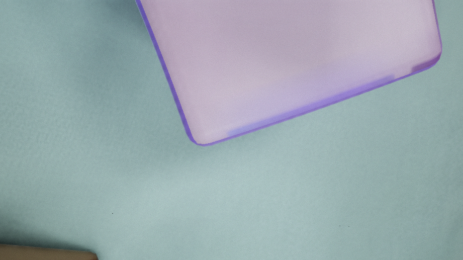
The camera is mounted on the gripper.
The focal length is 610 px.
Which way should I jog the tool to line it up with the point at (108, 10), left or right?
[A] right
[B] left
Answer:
[B]
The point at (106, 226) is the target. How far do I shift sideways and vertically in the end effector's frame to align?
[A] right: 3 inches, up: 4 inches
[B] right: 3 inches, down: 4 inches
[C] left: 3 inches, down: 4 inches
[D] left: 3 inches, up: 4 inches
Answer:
[C]
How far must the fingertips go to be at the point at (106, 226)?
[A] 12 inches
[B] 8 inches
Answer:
[B]
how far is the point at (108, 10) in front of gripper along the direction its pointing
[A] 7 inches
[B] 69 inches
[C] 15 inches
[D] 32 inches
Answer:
[A]
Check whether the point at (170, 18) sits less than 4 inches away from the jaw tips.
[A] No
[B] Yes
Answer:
[B]
